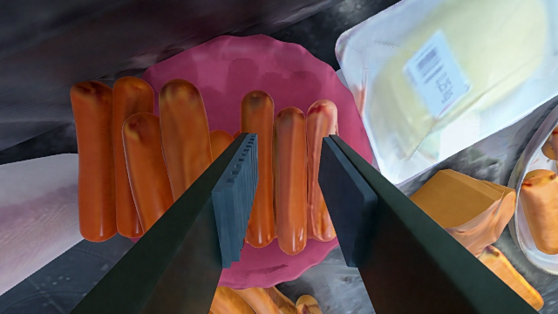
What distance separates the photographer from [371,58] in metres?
0.15

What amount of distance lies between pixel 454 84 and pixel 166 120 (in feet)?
0.74

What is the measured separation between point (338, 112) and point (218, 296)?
21.9 cm

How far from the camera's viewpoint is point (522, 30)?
15.7cm

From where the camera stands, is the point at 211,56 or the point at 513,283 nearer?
the point at 211,56

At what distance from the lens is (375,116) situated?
0.15 meters

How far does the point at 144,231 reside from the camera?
12.2 cm

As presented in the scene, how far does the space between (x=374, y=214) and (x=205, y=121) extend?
10.5 centimetres

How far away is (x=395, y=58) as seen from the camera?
149 millimetres

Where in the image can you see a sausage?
(290,198)

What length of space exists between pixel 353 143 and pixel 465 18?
0.13m

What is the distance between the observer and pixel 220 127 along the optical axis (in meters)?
0.17

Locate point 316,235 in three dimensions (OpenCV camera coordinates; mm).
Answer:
(31, 64, 149)

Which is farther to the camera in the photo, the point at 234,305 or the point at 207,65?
the point at 234,305

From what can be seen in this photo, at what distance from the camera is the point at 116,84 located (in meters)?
0.11

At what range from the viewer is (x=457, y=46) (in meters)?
0.15

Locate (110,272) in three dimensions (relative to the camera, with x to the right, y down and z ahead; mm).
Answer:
(-21, 14, 23)

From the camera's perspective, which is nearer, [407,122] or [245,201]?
[245,201]
